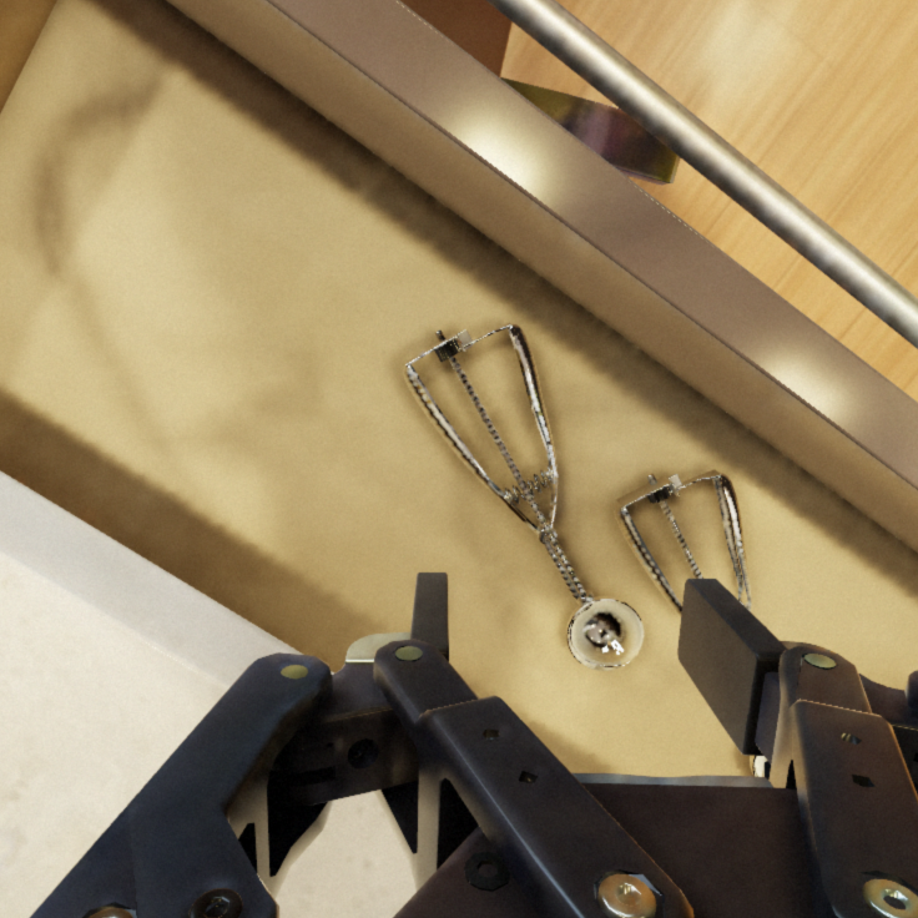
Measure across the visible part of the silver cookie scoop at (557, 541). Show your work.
Physical size: about 20.8 cm
Opposite edges: (453, 334), (620, 667)
Size in pixels = sqrt((620 - 453)^2 + (667 - 334)^2) = 373 px
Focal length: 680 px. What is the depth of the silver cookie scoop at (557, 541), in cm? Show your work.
Depth = focal length * physical size / size in pixels = 680 * 20.8 / 373 = 37.9 cm
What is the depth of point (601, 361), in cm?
36.4
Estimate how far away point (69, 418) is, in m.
0.37
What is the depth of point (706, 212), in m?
1.02
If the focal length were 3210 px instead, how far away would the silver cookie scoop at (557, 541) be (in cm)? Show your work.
Depth = focal length * physical size / size in pixels = 3210 * 20.8 / 373 = 179.0 cm
